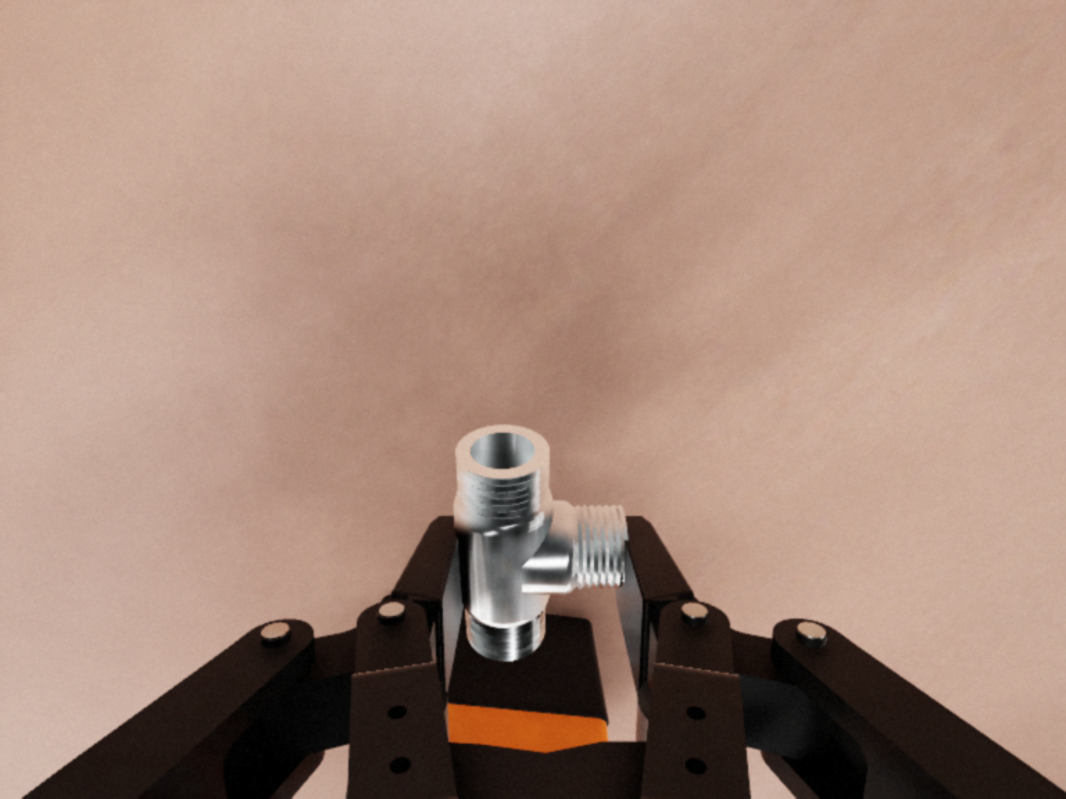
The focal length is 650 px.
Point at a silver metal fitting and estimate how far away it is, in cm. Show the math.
Position in the image: (503, 599)
Edges: (458, 547), (627, 530)
Span in the image = √((627 − 458)² + (547 − 530)²) = 170 px
Actual span ≈ 3.8 cm
Distance = focal length × actual span / span in the image = 650 × 3.8 / 170 = 14.5 cm
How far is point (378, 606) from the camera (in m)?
0.118
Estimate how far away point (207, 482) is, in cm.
19.8
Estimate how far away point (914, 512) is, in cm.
22.1
